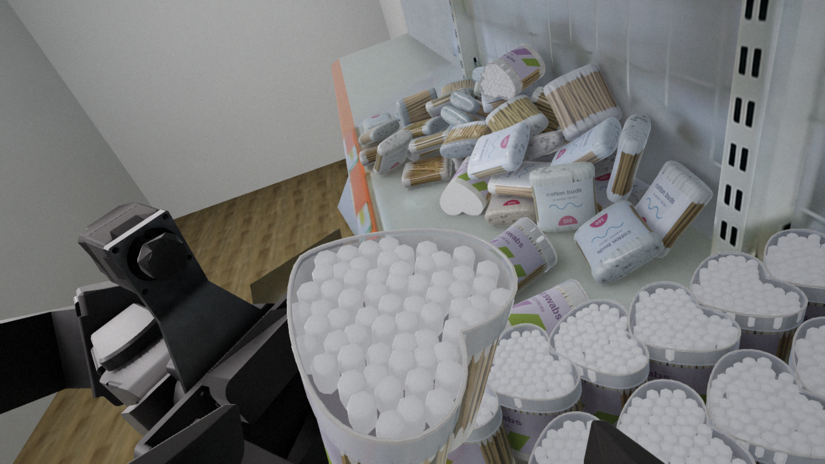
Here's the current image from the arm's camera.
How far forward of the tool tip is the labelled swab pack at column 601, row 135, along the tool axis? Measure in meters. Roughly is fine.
0.39 m.
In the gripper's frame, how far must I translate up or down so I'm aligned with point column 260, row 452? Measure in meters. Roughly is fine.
0.04 m down.
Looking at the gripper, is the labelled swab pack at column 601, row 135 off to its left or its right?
Right.
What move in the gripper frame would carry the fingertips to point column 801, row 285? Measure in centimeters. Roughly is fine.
23 cm right / 5 cm down / 17 cm forward.
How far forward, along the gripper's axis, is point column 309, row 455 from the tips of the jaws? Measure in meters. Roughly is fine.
0.06 m.
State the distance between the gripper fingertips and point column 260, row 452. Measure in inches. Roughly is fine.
3 in.
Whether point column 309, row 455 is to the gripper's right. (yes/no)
No.
